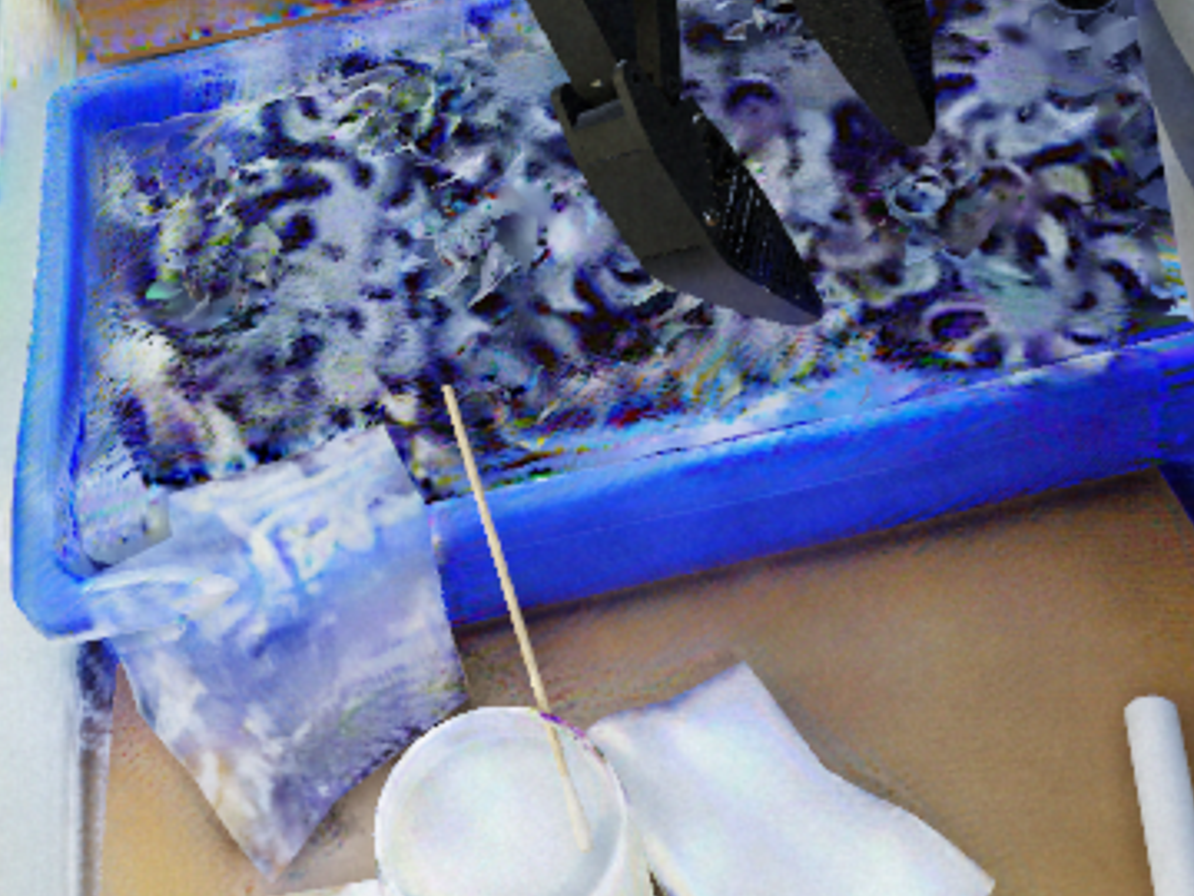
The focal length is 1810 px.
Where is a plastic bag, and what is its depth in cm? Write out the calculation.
Pixel: (323, 555)
Opposite edges: (159, 736), (430, 530)
Size in the image = √((430 - 159)² + (736 - 530)²) = 340 px
True size ≈ 11.3 cm
Distance from the camera = focal length · true size / size in the image = 1810 · 11.3 / 340 = 60.2 cm
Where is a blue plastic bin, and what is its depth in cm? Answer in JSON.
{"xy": [1013, 429], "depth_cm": 55.8}
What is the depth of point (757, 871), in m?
0.51
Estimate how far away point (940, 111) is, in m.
0.64
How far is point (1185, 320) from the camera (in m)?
0.57
